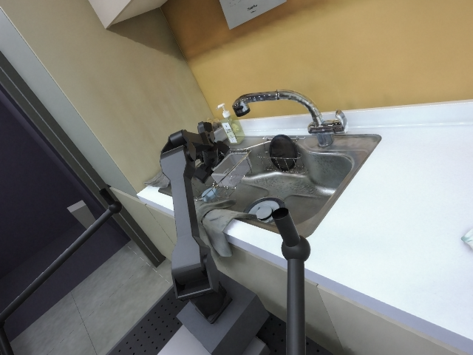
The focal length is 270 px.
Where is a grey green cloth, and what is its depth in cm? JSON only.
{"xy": [218, 218], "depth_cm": 81.9}
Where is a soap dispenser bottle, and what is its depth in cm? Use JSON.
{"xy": [233, 135], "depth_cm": 129.2}
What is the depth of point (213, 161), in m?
0.993
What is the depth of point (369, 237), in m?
0.564
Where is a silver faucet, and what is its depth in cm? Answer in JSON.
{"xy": [338, 125], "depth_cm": 87.6}
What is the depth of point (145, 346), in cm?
71.3
